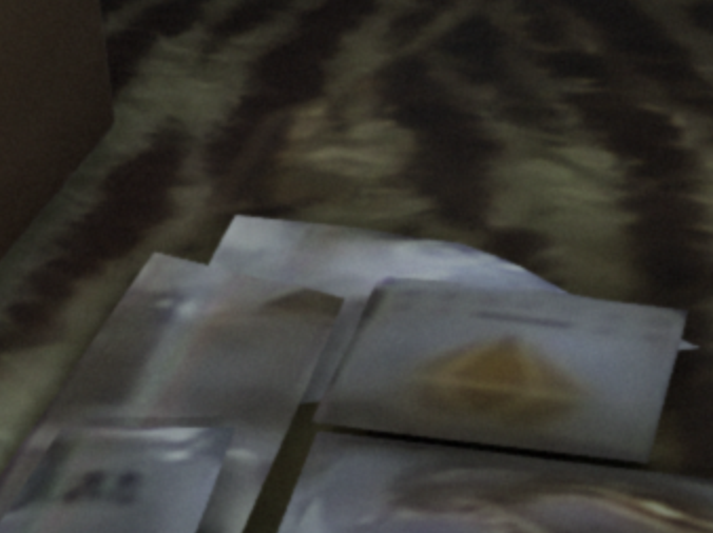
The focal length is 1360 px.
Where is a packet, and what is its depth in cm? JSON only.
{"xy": [617, 395], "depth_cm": 16.3}
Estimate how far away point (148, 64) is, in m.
0.274
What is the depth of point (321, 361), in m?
0.177
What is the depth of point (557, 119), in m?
0.247
